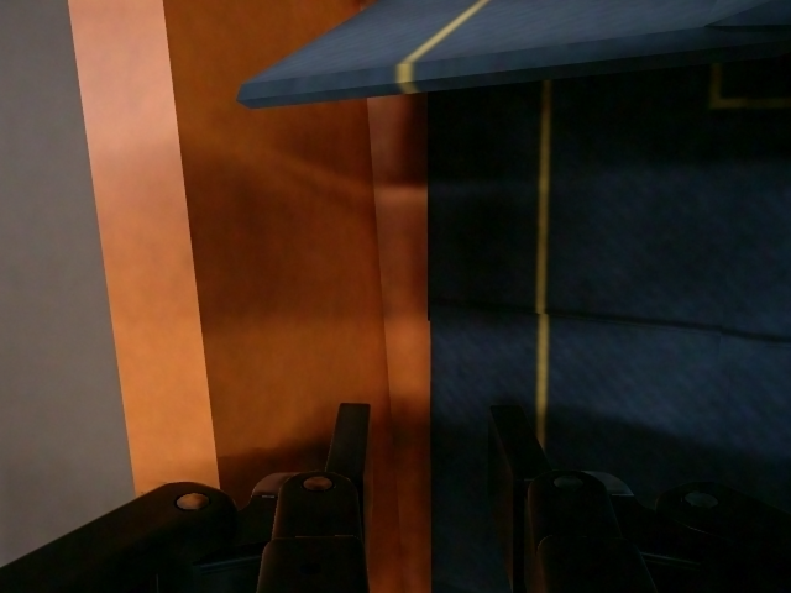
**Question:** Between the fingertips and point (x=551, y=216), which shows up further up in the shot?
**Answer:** Point (x=551, y=216).

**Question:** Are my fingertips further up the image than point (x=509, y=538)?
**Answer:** Yes.

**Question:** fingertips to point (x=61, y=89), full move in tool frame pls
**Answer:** 0.118 meters left; 0.088 meters up; 0.091 meters forward.

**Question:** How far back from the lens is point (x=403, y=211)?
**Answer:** 0.173 meters.

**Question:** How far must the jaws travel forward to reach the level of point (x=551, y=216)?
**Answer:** 0.008 meters.

